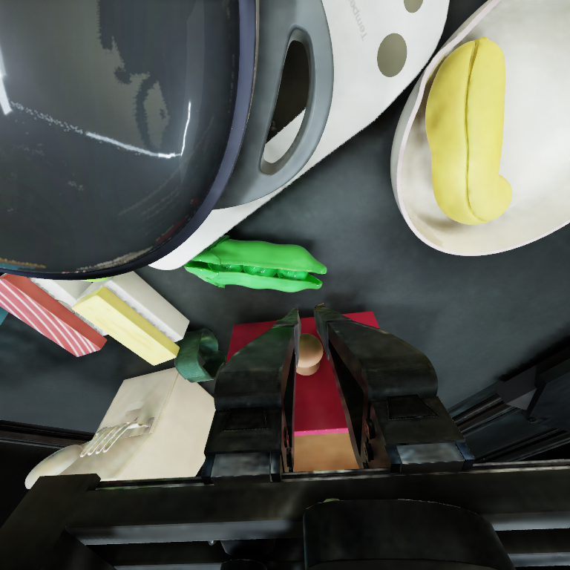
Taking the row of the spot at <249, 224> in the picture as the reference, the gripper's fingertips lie below it.
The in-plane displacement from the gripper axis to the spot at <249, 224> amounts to 0.037 meters to the left and 0.041 meters up.
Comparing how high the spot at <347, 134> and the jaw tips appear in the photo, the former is higher.
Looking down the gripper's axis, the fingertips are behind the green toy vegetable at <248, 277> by 0.019 meters.
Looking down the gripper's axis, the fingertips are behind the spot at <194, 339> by 0.038 meters.
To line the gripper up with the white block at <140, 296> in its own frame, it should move 0.121 meters to the left and 0.010 meters down.
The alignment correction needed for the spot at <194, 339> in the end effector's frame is 0.092 meters to the left and 0.059 meters down.
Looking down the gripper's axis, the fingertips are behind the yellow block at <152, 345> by 0.018 meters.
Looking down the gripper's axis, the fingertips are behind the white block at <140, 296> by 0.031 meters.
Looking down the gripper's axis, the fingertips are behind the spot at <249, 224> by 0.042 meters.
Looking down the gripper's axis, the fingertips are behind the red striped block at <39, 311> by 0.012 meters.
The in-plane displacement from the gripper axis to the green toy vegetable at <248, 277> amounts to 0.037 meters to the left and 0.013 meters up.
